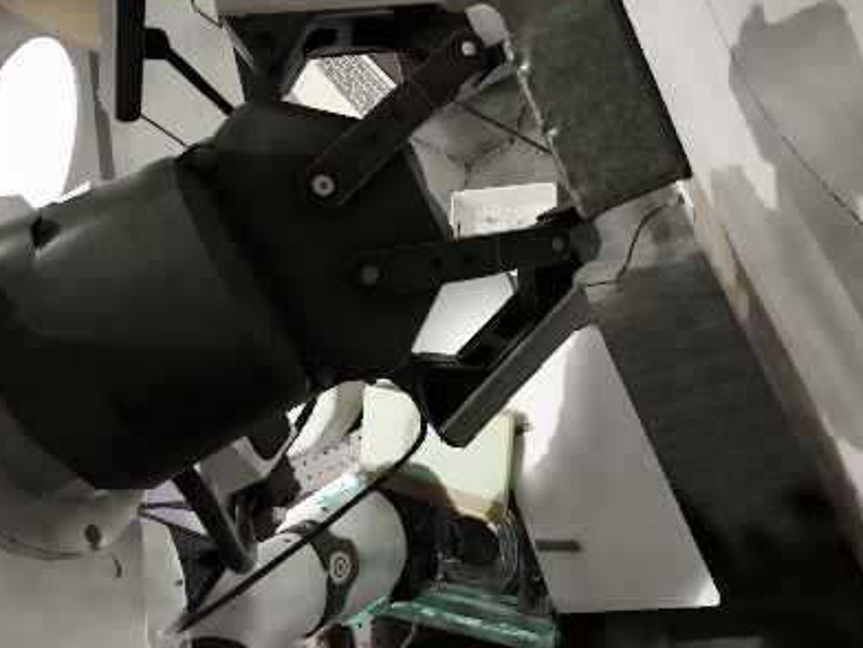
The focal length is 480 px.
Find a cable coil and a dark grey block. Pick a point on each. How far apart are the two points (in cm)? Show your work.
Cable coil: pixel (483, 578), depth ≈ 63.7 cm
Dark grey block: pixel (599, 142), depth ≈ 11.4 cm
Offset across the image ≈ 45.0 cm
Depth offset = 63.7 - 11.4 = 52.3 cm
Total distance = √(offset across the image² + depth offset²) = √(45.0² + 52.3²) = 69.0 cm
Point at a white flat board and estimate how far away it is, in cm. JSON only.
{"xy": [613, 483], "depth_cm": 55.1}
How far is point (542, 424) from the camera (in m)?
0.609
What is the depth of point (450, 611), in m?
0.634
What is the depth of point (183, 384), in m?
0.100
